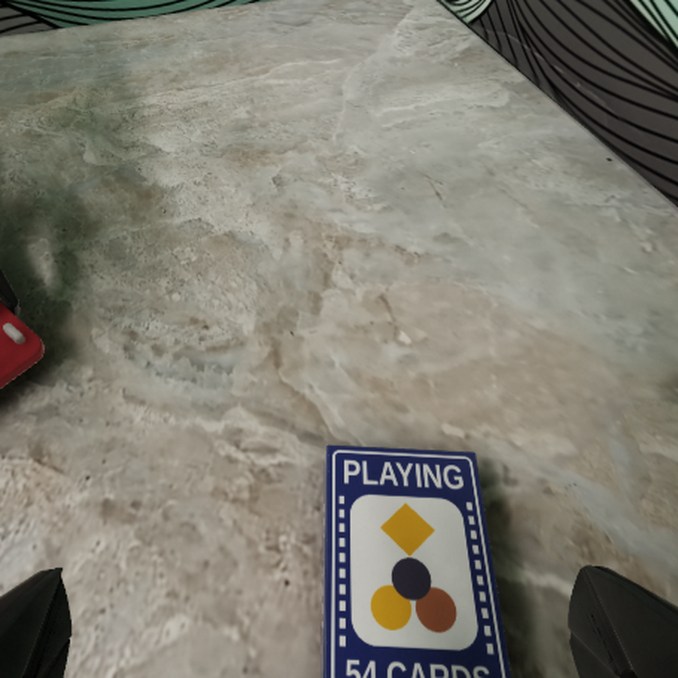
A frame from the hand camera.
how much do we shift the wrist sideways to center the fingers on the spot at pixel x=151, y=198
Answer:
9.5 cm to the left, roughly.
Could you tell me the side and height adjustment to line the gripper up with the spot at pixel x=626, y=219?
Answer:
Jog 19.8 cm to the right and 1.9 cm up.
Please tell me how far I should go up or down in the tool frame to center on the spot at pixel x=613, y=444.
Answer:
For the arm to point straight at the spot at pixel x=613, y=444, its up/down shift in gripper coordinates is 6.4 cm down.
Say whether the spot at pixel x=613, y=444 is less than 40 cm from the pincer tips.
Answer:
Yes
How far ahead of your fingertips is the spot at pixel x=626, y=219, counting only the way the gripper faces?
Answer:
That'd be 27.7 cm.
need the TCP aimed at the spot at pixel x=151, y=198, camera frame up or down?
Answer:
Up, in the image.
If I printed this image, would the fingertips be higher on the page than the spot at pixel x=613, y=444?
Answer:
No.
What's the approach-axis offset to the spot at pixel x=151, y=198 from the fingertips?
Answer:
The spot at pixel x=151, y=198: 28.1 cm.
